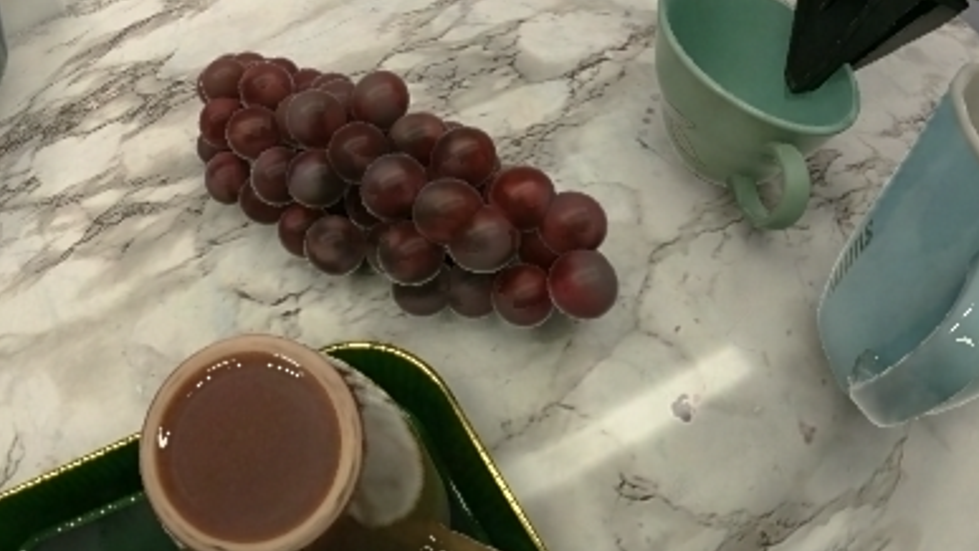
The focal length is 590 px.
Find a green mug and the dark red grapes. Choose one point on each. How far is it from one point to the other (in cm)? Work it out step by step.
Green mug: at (712, 29), depth ≈ 23.8 cm
Dark red grapes: at (502, 211), depth ≈ 17.7 cm
Offset across the image ≈ 13.7 cm
Depth offset = 23.8 − 17.7 = 6.1 cm
Total distance = √(offset across the image² + depth offset²) = √(13.7² + 6.1²) = 15.0 cm
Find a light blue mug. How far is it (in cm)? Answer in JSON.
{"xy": [965, 251], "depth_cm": 11.0}
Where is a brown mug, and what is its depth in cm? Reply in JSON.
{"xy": [309, 486], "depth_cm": 9.1}
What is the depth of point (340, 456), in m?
0.093
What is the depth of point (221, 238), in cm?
22.8
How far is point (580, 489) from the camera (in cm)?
17.3
